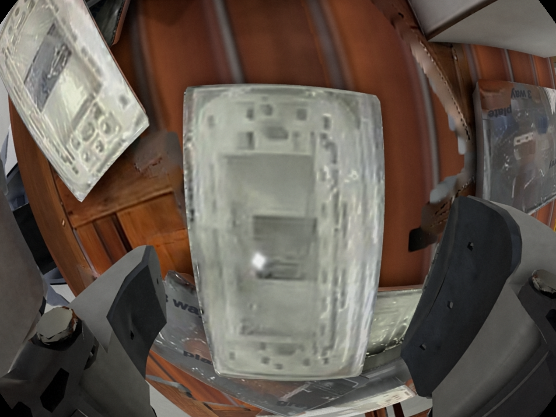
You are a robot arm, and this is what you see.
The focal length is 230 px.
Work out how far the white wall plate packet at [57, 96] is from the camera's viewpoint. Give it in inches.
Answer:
2.4 inches
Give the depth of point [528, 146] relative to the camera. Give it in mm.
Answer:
78 millimetres
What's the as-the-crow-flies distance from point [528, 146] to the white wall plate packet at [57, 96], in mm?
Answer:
259 millimetres
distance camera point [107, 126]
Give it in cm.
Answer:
7.3 centimetres
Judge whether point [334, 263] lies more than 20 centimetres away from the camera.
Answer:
No
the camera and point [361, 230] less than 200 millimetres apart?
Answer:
Yes
